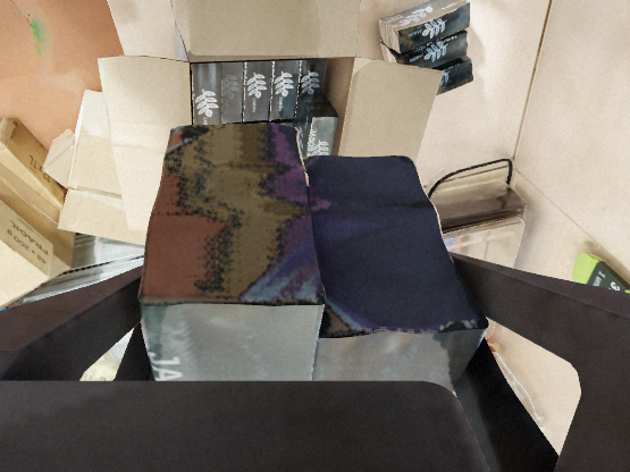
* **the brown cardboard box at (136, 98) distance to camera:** 55.1cm.
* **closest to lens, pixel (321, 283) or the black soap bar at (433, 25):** Pixel (321, 283).
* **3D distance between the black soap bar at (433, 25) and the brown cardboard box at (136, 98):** 39.1cm.
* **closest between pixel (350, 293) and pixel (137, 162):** Pixel (350, 293).
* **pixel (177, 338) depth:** 10.0cm.
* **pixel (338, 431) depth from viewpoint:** 5.3cm.
